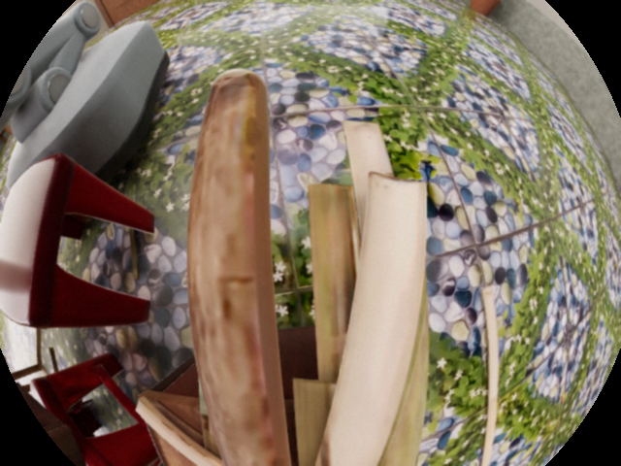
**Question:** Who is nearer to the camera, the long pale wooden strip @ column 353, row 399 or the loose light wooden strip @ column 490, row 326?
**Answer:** long pale wooden strip

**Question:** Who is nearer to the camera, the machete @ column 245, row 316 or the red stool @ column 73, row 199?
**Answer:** machete

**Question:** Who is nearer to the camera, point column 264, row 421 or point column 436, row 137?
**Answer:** point column 264, row 421

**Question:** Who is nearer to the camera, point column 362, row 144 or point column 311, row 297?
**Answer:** point column 362, row 144

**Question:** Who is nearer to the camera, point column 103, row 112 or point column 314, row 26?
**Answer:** point column 103, row 112

